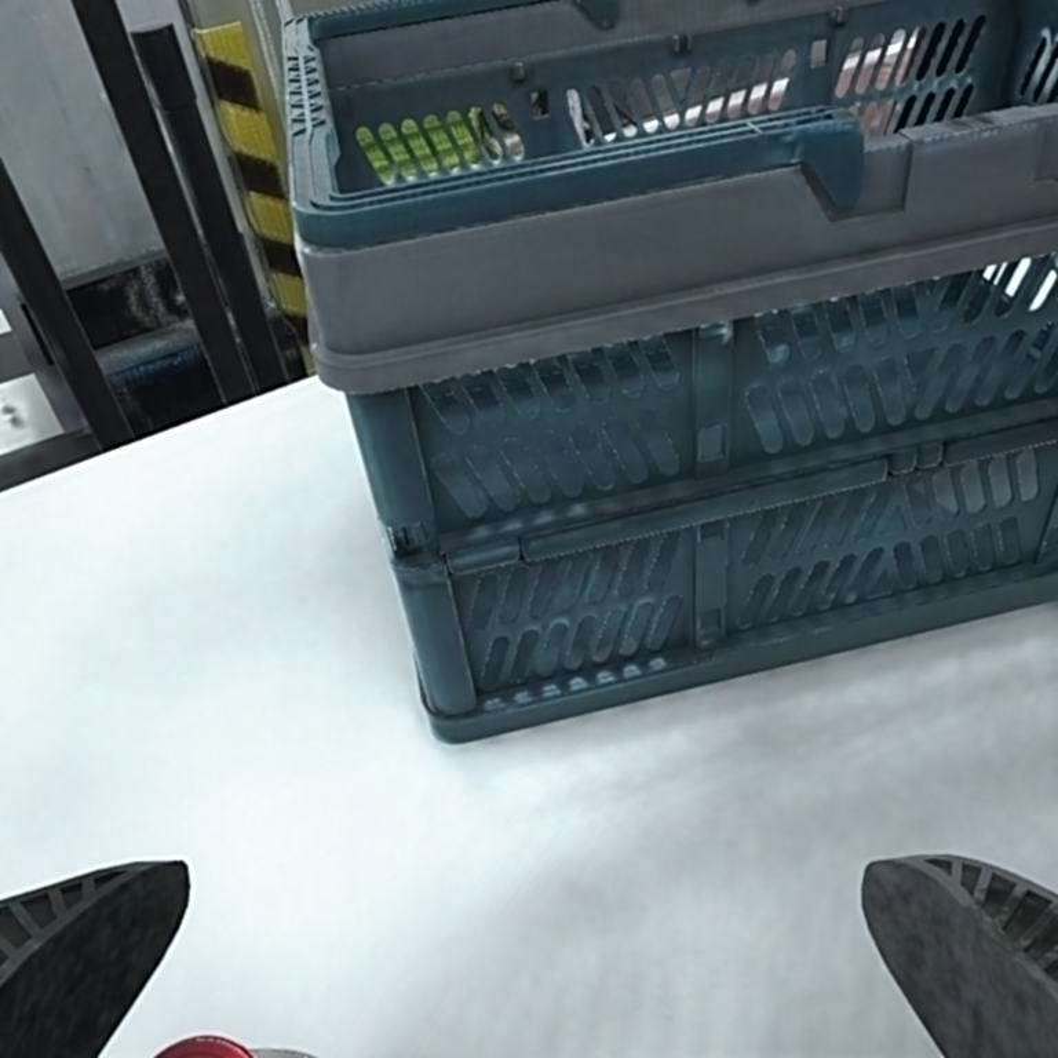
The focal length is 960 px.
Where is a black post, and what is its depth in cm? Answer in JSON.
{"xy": [40, 274], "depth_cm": 149.7}
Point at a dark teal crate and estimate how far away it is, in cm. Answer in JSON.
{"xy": [659, 332], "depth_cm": 31.8}
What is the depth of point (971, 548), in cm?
44.0
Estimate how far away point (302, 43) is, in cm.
45.9
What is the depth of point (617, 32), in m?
0.533
